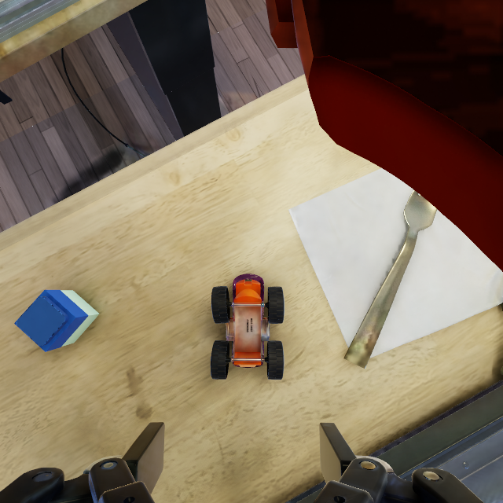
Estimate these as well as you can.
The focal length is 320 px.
(1) right shift needed to reach pixel (193, 239)? True or false?
Solution: False.
(2) Left or right: where is the blue toy block at (43, 314) relative to the jaws?
Solution: Left.
(3) Point the gripper at the orange toy car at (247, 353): going by the camera picture, up or down?
Solution: Up.
(4) What's nearer the fingertips, pixel (249, 181) or the metal fork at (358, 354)?
Solution: The metal fork.
